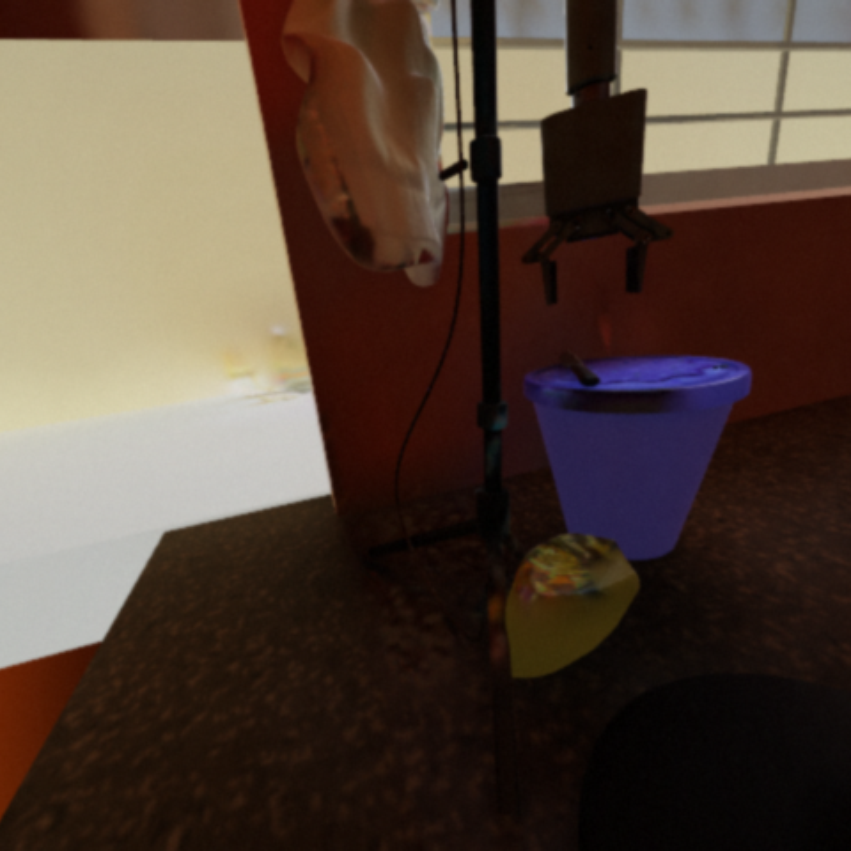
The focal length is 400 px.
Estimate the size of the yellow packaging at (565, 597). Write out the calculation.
True size ≈ 11.2 cm
Endpoints: (507, 632), (627, 560)
Size in pixels = √((627 − 507)² + (632 − 560)²) = 140 px
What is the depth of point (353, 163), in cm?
39.8
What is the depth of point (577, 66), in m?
0.395
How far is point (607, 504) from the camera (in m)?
0.460
